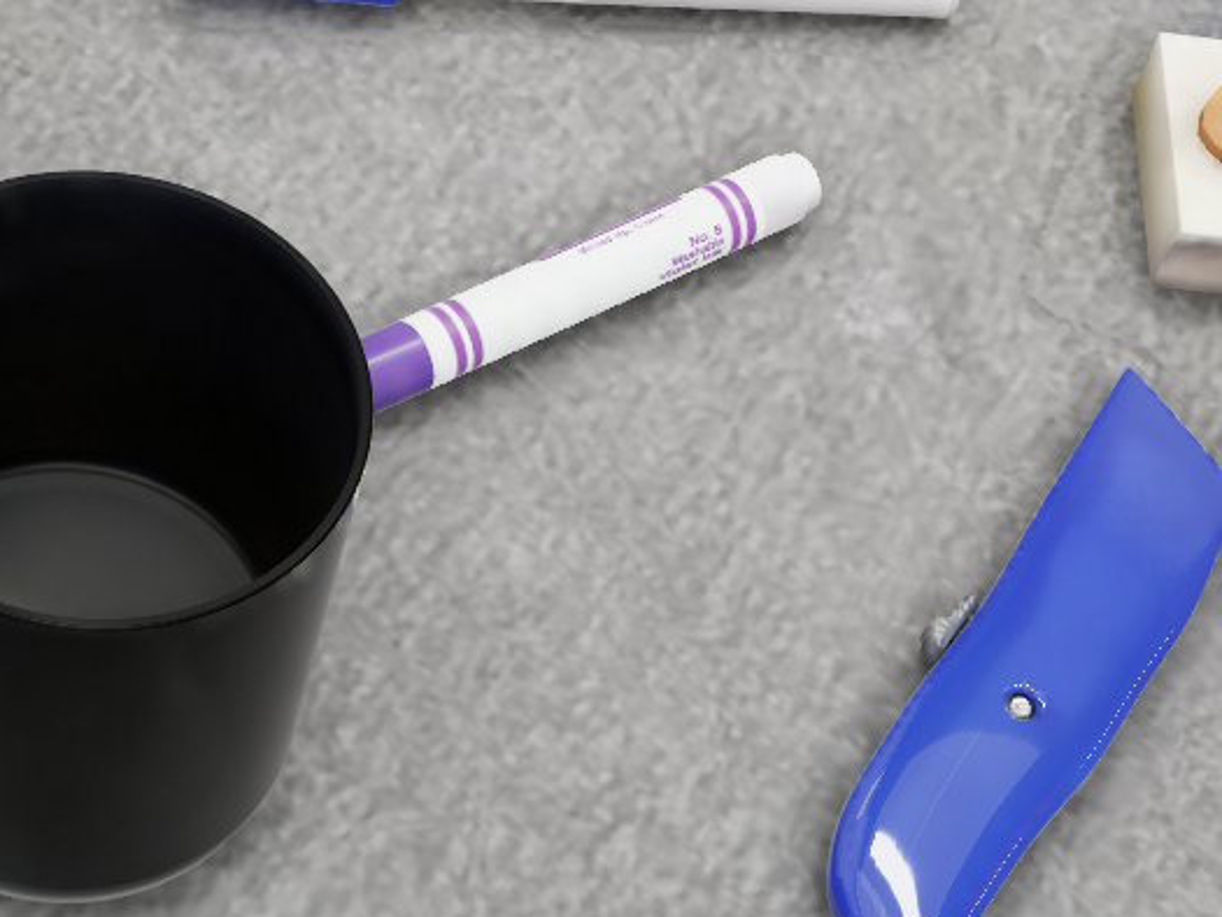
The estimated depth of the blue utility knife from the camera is 574 mm.
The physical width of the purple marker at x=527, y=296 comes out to 14 mm.
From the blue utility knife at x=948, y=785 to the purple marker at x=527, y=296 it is 121 mm.
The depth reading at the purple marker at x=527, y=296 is 618 mm.
